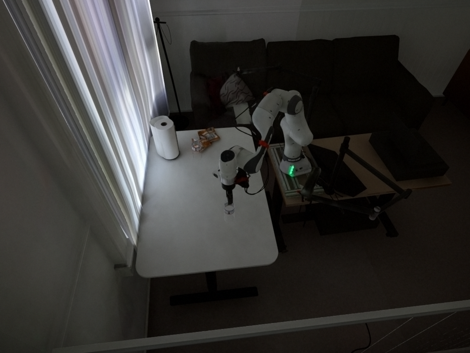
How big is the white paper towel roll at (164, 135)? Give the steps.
True size ≈ 31.2 cm
Endpoints: (159, 115), (170, 159)
Size in pixels = sqrt((170 - 159)^2 + (159 - 115)^2) = 45 px
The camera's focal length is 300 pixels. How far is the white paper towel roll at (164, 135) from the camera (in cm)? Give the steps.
Depth = focal length * true size / size in pixels = 300 * 31.2 / 45 = 208.0 cm
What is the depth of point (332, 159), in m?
2.054
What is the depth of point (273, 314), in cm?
217.0
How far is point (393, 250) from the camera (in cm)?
252.1
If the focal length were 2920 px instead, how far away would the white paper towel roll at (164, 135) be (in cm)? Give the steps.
Depth = focal length * true size / size in pixels = 2920 * 31.2 / 45 = 2024.5 cm
